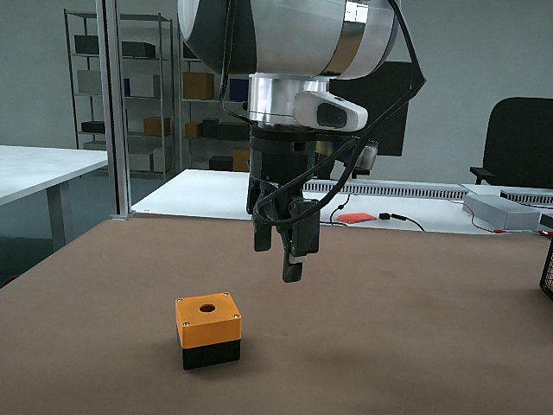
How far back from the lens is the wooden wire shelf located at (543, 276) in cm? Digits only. 77.0
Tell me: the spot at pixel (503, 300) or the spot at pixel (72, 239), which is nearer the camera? spot at pixel (503, 300)
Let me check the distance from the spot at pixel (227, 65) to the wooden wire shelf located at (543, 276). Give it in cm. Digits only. 76.7
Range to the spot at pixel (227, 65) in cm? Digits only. 28.6
